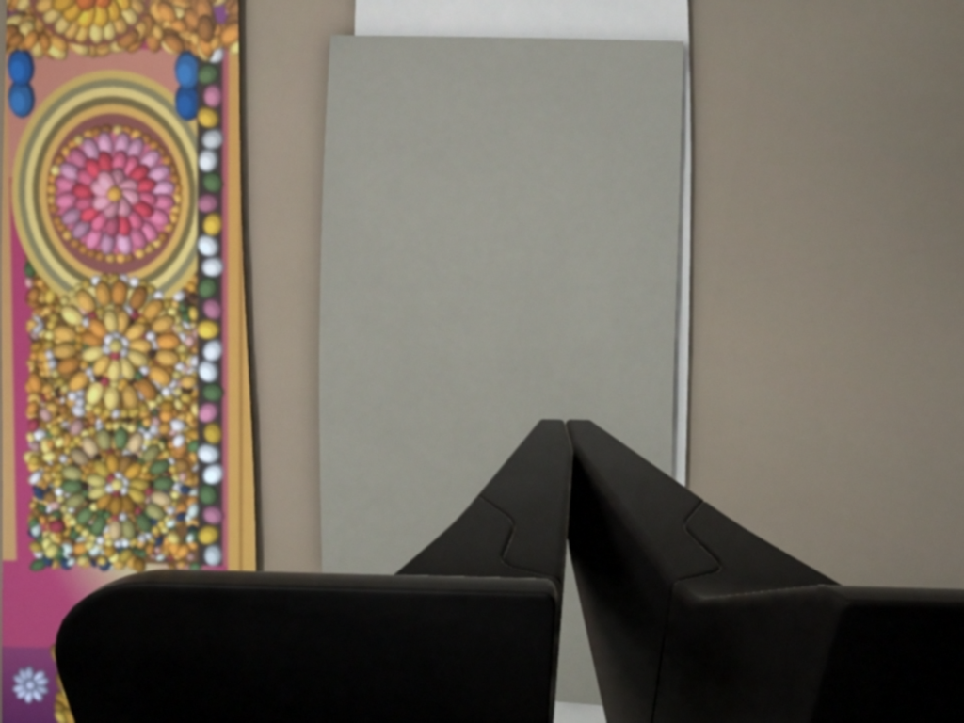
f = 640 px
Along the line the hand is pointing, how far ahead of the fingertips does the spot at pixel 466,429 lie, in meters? 0.128 m
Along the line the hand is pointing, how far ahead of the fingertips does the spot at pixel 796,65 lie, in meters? 0.180 m
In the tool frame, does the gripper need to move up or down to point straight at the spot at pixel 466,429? Down
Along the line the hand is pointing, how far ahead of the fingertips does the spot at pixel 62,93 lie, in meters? 0.171 m
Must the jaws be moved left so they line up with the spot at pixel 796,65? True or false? False
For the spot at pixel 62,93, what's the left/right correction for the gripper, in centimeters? 18.4 cm to the left
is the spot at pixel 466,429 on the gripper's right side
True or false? False
